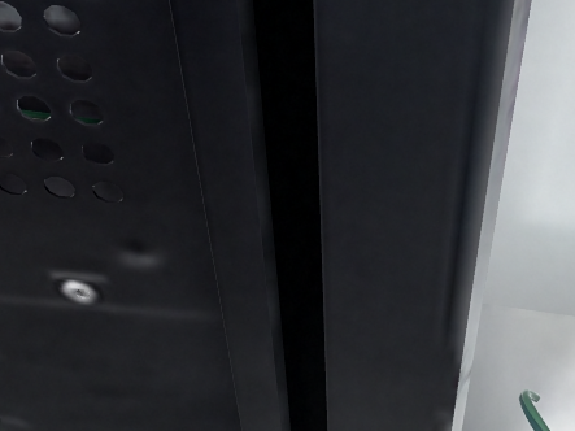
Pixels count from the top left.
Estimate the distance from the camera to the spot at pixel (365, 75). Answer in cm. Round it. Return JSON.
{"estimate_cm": 11}
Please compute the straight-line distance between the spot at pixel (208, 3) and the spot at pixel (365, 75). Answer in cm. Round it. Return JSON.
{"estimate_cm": 2}
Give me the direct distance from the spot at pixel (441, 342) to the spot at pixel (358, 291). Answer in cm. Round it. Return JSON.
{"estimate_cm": 2}
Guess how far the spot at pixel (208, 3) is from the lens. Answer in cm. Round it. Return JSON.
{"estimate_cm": 11}
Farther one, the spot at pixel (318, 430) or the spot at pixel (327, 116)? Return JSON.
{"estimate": "spot at pixel (318, 430)"}
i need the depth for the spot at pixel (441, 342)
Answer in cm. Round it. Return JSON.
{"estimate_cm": 15}
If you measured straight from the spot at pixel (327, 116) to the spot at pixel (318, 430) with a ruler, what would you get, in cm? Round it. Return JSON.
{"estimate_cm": 12}
